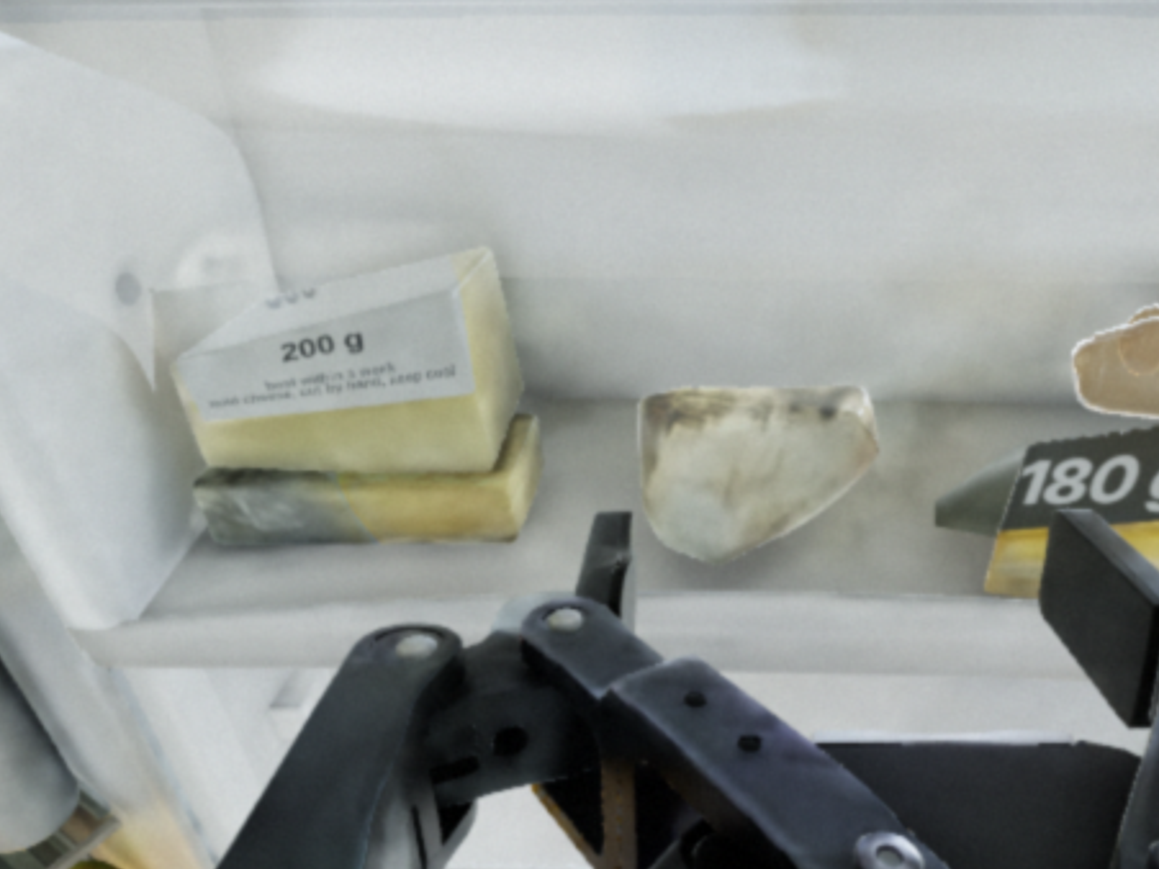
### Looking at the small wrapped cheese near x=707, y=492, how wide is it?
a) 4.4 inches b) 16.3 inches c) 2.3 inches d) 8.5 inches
c

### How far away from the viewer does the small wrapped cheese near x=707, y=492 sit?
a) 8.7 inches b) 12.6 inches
a

